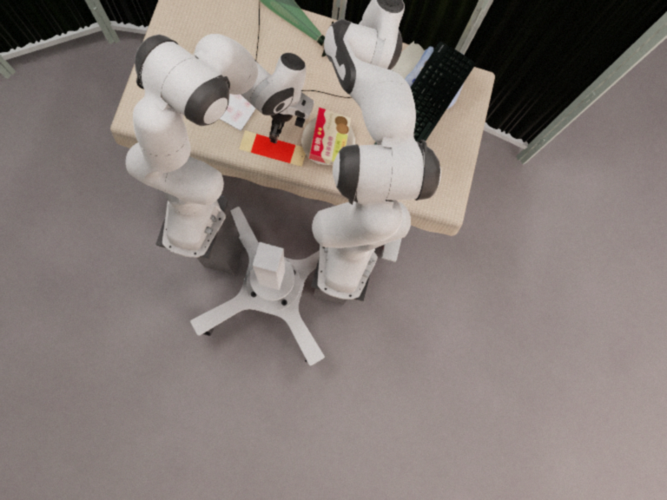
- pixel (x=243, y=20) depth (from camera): 1.93 m
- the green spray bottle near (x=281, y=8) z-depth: 1.88 m
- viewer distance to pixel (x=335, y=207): 1.39 m
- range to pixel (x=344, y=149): 1.09 m
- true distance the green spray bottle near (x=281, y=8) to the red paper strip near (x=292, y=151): 0.50 m
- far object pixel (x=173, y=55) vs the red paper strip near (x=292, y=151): the red paper strip near (x=292, y=151)
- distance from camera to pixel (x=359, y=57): 1.31 m
